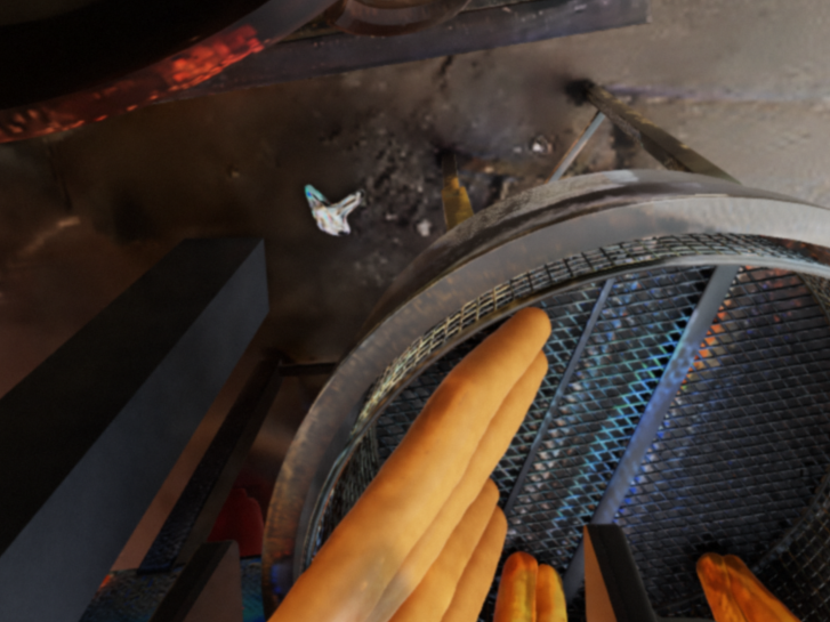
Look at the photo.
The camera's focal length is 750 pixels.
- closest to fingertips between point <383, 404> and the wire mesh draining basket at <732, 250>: Point <383, 404>.
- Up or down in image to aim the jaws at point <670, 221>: Up.
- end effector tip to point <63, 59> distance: 27.0 cm.
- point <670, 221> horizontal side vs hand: Right.
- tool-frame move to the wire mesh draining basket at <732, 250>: 14.8 cm right, 3.6 cm up and 24.1 cm forward.
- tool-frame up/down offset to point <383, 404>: 4.2 cm down.
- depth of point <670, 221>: 37.6 cm.
